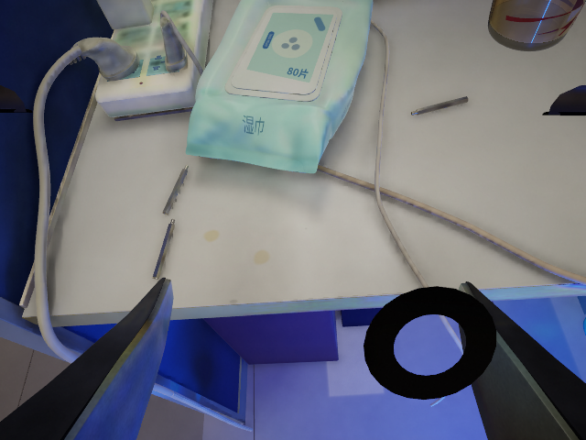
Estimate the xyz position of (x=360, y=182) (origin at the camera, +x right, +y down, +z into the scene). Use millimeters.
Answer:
(52, -29, 316)

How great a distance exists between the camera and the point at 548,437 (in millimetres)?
84

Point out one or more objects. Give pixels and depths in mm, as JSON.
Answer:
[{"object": "grey plug", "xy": [95, 49], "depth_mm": 354}, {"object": "hexagonal rod", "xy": [179, 182], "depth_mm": 342}, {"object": "small plug", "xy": [177, 60], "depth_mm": 366}]

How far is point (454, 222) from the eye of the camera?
11.37 inches

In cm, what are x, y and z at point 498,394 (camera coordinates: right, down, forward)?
(5.1, 4.3, 10.1)

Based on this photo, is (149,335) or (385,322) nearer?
(385,322)

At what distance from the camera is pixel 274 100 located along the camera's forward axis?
322 mm

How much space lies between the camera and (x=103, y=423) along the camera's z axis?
8.8cm

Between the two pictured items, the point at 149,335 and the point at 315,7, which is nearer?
the point at 149,335

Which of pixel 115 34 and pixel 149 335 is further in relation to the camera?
pixel 115 34

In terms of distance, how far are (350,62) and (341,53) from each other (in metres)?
0.012

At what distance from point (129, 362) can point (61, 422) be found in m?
0.019

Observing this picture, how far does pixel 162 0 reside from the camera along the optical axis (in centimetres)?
43.9

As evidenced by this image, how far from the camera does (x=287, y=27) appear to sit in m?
0.366

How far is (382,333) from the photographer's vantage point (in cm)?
1.8

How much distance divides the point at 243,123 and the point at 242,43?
0.093 metres

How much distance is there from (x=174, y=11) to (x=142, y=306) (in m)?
0.406

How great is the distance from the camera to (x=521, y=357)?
9.5cm
